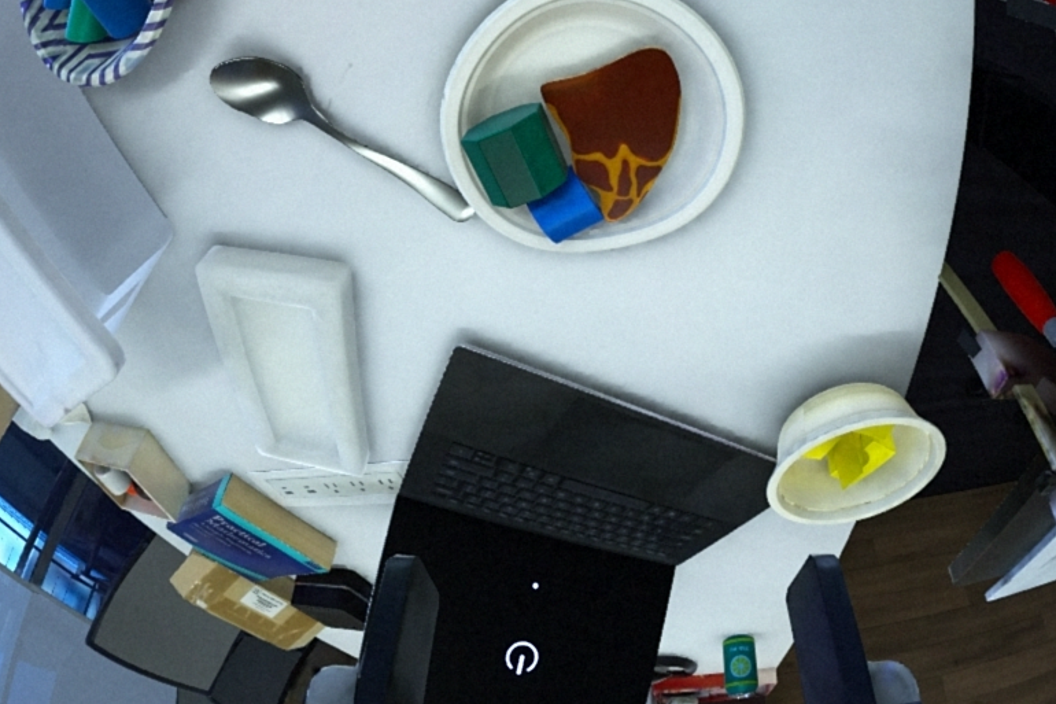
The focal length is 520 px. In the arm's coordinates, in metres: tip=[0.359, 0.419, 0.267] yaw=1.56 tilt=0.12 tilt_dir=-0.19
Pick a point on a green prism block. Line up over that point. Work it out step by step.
Green prism block: pixel (513, 146)
Going straight down, the gripper lands at: (611, 178)
Error right in the picture ≈ -0.045 m
Error up in the picture ≈ 0.028 m
Picture right, in the arm's axes = (cos(yaw), sin(yaw)) = (cos(1.56), sin(1.56)) = (0.011, 1.000)
Picture up, in the arm's axes = (-sin(yaw), cos(yaw)) = (-1.000, 0.011)
Move = error right × picture right + error up × picture up = -0.045 × (0.011, 1.000) + 0.028 × (-1.000, 0.011) = (-0.028, -0.045) m
New position = tip + move = (0.359, 0.419) + (-0.028, -0.045) = (0.331, 0.374) m
Distance to move = √((-0.028)² + (-0.045)²) = 0.053 m
Lined up before the move (within 0.02 m)? 0.053 ≥ 0.02, so no
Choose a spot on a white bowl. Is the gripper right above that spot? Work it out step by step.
White bowl: pixel (916, 441)
Going straight down, the gripper lands at: (611, 178)
Error right in the picture ≈ 0.266 m
Error up in the picture ≈ -0.198 m
Picture right, in the arm's axes = (cos(yaw), sin(yaw)) = (cos(1.56), sin(1.56)) = (0.011, 1.000)
Picture up, in the arm's axes = (-sin(yaw), cos(yaw)) = (-1.000, 0.011)
Move = error right × picture right + error up × picture up = 0.266 × (0.011, 1.000) + (-0.198) × (-1.000, 0.011) = (0.201, 0.264) m
New position = tip + move = (0.359, 0.419) + (0.201, 0.264) = (0.560, 0.683) m
Distance to move = √(0.201² + 0.264²) = 0.332 m
Lined up (within 0.02 m)? 0.332 ≥ 0.02, so no
